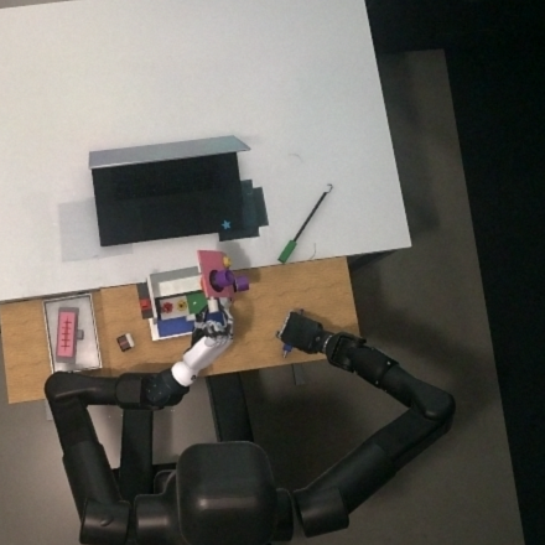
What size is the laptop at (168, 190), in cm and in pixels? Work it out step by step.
Physical size ≈ 37.1 cm
Opposite edges: (95, 199), (240, 182)
Apparent size = √((240 − 95)² + (199 − 182)²) = 146 px
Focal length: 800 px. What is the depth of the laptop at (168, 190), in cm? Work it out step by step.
Depth = focal length × physical size ÷ apparent size = 800 × 37.1 ÷ 146 = 203.3 cm
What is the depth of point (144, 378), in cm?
171.9
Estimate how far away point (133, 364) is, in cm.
197.4
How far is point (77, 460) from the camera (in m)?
1.606
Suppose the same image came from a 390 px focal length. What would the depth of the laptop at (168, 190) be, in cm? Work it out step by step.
Depth = focal length × physical size ÷ apparent size = 390 × 37.1 ÷ 146 = 99.1 cm
